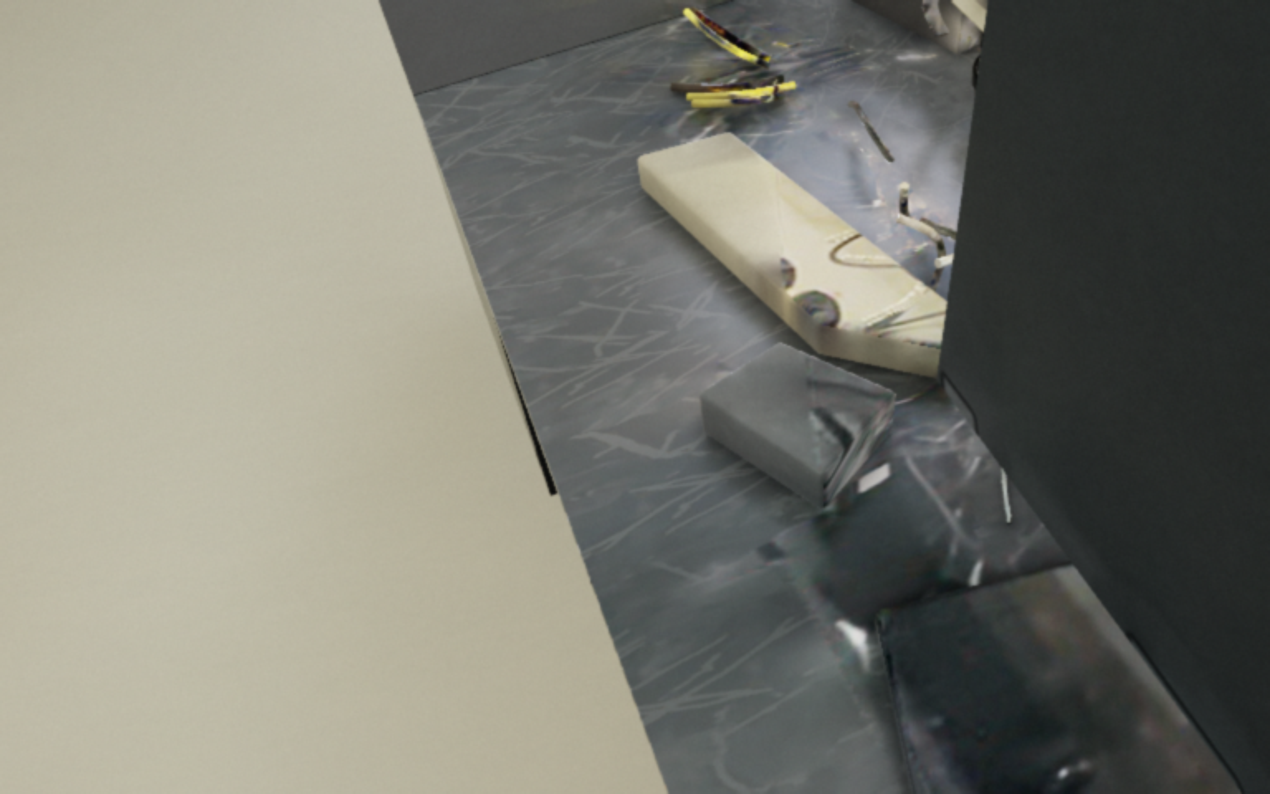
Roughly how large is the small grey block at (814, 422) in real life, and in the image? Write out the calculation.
Physical size ≈ 9.4 cm
Opposite edges: (735, 370), (867, 457)
Size in the image = sqrt((867 - 735)^2 + (457 - 370)^2) = 158 px
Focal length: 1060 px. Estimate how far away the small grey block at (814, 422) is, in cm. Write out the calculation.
Depth = focal length * physical size / size in the image = 1060 * 9.4 / 158 = 63.1 cm
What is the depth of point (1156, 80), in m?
0.330
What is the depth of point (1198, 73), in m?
0.312
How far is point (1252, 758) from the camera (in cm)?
40.0
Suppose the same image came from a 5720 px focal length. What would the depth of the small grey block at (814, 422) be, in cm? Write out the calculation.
Depth = focal length * physical size / size in the image = 5720 * 9.4 / 158 = 340.3 cm
